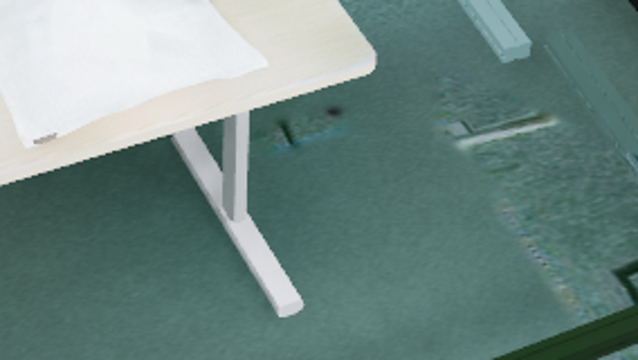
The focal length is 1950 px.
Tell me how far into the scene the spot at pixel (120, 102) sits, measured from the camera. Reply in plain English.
Roughly 9.5 feet from the viewpoint.
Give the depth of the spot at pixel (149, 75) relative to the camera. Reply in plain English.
9.6 feet or so.
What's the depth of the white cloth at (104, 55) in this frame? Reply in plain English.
9.6 feet, roughly.
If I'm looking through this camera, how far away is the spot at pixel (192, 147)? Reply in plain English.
It's roughly 12.0 feet from the lens.
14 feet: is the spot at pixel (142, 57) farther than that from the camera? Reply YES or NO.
NO
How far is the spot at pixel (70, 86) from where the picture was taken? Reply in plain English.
Close to 9.5 feet.
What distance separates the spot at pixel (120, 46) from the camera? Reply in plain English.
9.7 feet, roughly.
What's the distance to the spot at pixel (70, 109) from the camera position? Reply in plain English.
9.4 feet or so.
